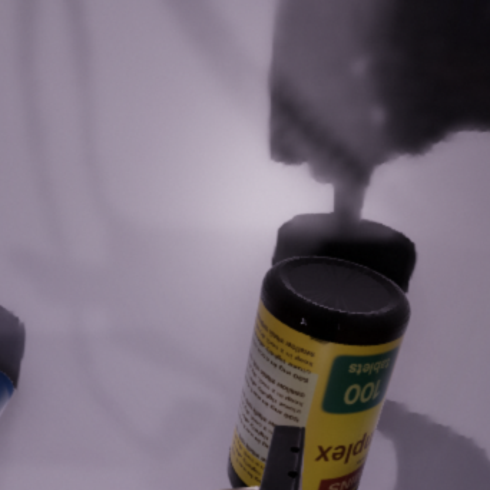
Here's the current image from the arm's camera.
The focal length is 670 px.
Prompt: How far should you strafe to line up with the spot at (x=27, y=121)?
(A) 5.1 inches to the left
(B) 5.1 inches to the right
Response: A

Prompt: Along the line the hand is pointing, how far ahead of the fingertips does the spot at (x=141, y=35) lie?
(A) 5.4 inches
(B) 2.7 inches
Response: B

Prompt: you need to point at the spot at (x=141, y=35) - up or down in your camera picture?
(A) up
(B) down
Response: A

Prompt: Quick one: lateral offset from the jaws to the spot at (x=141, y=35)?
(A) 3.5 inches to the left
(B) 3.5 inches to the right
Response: A

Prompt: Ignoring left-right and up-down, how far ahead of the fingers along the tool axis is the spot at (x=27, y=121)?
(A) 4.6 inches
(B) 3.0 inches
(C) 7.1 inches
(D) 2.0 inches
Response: B

